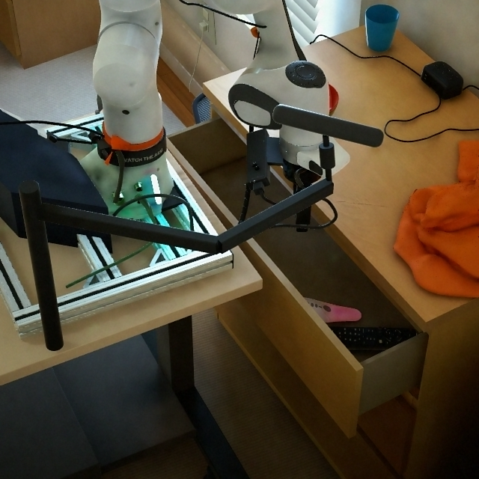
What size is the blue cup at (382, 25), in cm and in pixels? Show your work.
Physical span ≈ 10.6 cm
Edge pixels: (382, 4), (382, 51)
Apparent span = 51 − 4 = 47 px
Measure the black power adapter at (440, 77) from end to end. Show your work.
Physical span ≈ 9.9 cm
Edge pixels: (426, 64), (459, 94)
Apparent span = √((459 − 426)² + (94 − 64)²) = 45 px
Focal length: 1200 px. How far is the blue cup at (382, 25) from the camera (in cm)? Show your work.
Distance = focal length × physical span / apparent span = 1200 × 10.6 / 47 = 270.6 cm
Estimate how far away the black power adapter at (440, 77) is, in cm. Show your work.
Distance = focal length × physical span / apparent span = 1200 × 9.9 / 45 = 264.0 cm
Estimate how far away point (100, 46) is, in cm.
209.6
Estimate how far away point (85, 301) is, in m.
2.159
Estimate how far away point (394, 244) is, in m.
2.283
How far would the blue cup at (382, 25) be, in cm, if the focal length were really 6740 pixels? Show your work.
Distance = focal length × physical span / apparent span = 6740 × 10.6 / 47 = 1520.1 cm
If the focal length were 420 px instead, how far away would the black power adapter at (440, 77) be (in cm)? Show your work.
Distance = focal length × physical span / apparent span = 420 × 9.9 / 45 = 92.4 cm
